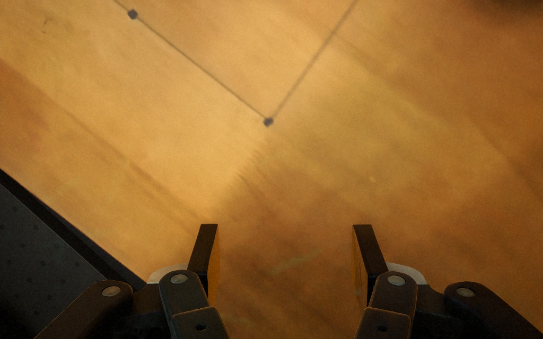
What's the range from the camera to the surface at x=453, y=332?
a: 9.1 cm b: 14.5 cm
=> b: 14.5 cm
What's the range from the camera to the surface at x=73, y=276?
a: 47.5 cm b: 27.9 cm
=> a: 47.5 cm
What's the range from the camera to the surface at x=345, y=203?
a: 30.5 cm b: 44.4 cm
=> a: 30.5 cm
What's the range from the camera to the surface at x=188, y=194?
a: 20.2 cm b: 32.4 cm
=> b: 32.4 cm
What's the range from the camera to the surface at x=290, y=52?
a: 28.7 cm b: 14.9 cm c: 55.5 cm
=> a: 28.7 cm
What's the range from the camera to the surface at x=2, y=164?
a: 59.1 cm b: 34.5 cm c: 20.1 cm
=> b: 34.5 cm
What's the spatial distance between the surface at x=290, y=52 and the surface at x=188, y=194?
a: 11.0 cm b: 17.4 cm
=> a: 11.0 cm
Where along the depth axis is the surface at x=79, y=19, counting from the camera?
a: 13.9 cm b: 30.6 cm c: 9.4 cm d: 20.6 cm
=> b: 30.6 cm
